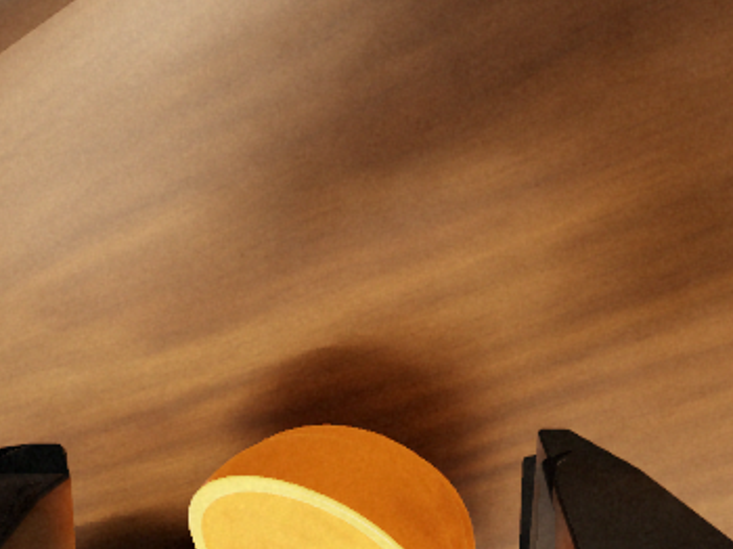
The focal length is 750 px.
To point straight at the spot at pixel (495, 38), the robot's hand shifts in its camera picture up.
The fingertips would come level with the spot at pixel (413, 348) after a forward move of 4 centimeters.
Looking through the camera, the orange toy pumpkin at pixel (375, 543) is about 10 centimeters away.
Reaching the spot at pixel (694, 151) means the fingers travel 5 centimeters to the right, 4 centimeters up and 2 centimeters forward.
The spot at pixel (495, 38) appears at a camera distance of 10 centimeters.
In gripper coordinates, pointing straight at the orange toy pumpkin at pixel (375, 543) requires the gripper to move down.
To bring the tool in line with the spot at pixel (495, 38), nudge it right.
